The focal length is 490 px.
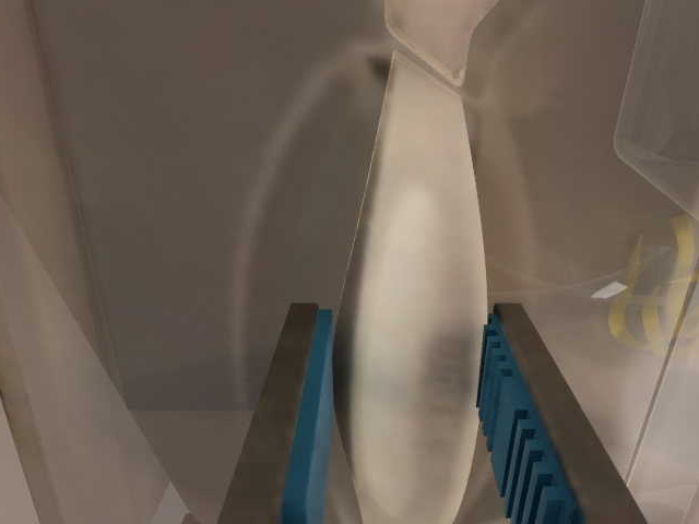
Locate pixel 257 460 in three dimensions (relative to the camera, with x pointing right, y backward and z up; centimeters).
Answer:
(-1.2, -6.7, -2.7)

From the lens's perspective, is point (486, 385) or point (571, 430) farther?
point (486, 385)

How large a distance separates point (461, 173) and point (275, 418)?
5.3cm

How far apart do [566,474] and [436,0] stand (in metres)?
0.07

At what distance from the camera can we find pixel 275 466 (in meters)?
0.07

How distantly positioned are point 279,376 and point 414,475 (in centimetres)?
5.1

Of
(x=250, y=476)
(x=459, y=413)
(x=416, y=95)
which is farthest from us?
(x=459, y=413)

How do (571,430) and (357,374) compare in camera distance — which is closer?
(571,430)

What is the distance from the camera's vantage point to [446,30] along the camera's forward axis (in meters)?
0.08

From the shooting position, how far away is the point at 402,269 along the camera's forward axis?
0.306 feet

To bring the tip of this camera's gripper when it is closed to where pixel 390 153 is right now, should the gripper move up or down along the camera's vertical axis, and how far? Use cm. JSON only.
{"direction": "up", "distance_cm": 3.8}

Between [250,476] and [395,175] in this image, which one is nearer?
[250,476]

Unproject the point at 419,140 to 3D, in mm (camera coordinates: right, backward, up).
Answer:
(13, -87, 22)

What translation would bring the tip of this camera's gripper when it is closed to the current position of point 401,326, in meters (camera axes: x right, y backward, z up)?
(-0.002, 0.009, 0.006)

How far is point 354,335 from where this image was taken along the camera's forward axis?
0.324 ft

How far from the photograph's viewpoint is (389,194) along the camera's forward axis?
0.09m

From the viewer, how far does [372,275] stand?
94mm

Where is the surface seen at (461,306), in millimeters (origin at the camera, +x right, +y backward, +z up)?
(22, -95, -9)

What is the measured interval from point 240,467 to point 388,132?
0.06 m

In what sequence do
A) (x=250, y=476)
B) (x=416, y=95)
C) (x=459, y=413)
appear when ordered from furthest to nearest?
(x=459, y=413) > (x=416, y=95) > (x=250, y=476)

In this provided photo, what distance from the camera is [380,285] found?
0.310 ft

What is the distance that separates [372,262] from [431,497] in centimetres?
6.2

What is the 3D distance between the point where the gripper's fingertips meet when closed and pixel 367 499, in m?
0.04

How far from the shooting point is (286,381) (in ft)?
0.27

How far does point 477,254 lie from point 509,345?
18 mm

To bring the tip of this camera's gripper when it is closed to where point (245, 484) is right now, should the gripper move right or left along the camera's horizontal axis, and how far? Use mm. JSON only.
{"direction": "left", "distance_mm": 25}

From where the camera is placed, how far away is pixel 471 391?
0.337ft
